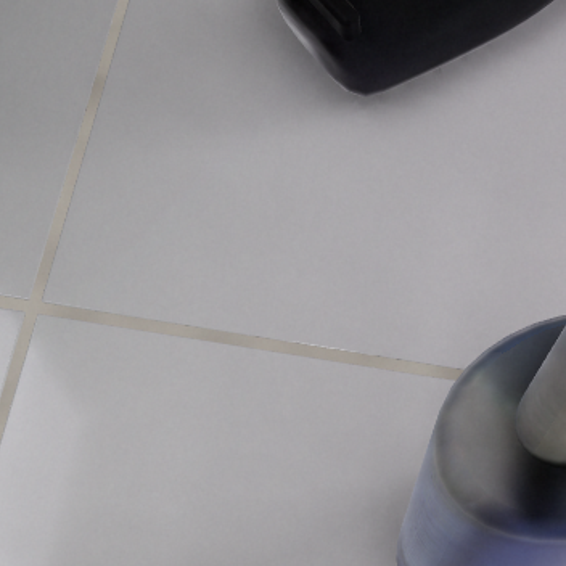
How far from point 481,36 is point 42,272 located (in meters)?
0.142

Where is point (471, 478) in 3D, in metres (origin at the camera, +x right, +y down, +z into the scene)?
(0.031, 0.032, 0.193)

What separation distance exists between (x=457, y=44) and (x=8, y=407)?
0.526ft

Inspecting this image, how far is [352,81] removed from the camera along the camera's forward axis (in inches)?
13.04

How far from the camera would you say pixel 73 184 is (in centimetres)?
33.9

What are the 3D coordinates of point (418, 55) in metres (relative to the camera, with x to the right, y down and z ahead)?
(0.039, -0.065, 0.331)

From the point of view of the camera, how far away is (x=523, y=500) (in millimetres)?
191

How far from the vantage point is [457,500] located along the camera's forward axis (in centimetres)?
19.5

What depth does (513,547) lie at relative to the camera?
0.658 ft

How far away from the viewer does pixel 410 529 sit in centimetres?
25.1

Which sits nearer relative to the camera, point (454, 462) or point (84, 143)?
point (454, 462)

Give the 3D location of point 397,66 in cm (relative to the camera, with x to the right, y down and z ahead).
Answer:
(3.3, -6.1, 33.0)

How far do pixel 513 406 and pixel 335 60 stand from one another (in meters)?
0.157

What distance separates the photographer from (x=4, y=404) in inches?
12.37

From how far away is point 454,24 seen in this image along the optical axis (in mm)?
330

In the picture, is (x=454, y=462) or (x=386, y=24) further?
(x=386, y=24)

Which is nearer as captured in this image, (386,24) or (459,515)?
(459,515)

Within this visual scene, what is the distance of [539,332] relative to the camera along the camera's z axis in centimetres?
20.3
